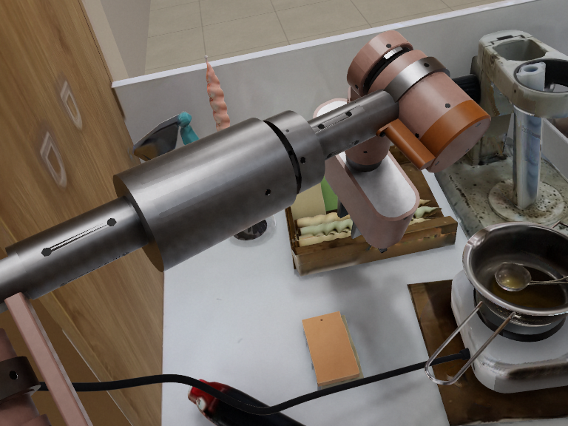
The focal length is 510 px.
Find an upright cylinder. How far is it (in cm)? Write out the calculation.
Position in the image: (523, 123)
Endpoints: (513, 158), (540, 159)
Span in pixels = sqrt((540 - 513)^2 + (159 - 158)^2) = 27 px
Physical span: about 3.5 cm
Distance from the camera = focal length * physical span / span in pixels = 510 * 3.5 / 27 = 66.1 cm
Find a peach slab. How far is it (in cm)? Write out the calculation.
Position in the image: (330, 342)
Endpoints: (310, 353), (349, 343)
Span in pixels = sqrt((349 - 310)^2 + (353 - 343)^2) = 40 px
Physical span: about 4.9 cm
Distance from the camera = focal length * physical span / span in pixels = 510 * 4.9 / 40 = 62.5 cm
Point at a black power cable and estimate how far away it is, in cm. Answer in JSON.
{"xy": [208, 388], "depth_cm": 42.0}
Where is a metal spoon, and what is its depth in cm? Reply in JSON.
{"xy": [509, 271], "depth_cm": 56.5}
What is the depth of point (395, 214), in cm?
47.4
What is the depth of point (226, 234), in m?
0.29
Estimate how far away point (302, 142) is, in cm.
30.0
